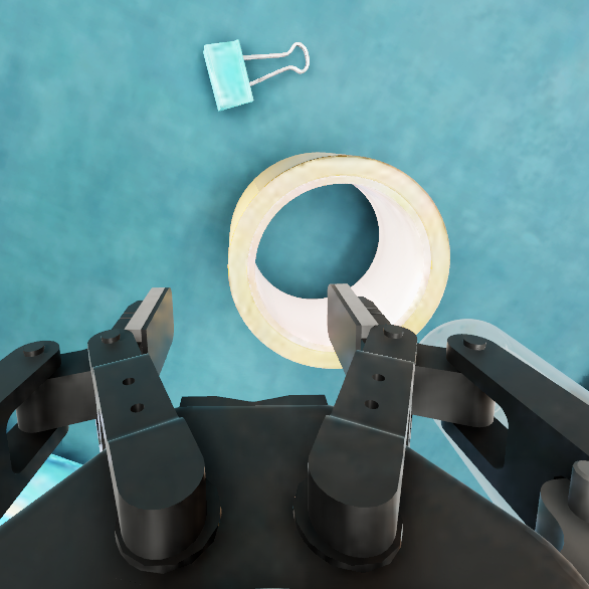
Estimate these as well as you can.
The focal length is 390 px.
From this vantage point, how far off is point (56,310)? 22.5 cm or so.
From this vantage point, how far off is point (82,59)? 17.4 cm or so.
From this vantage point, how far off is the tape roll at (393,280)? 21.4 cm or so.
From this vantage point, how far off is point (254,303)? 18.2 cm or so.
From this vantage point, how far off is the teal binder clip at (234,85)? 18.3 cm or so.
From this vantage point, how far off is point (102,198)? 20.4 cm or so.
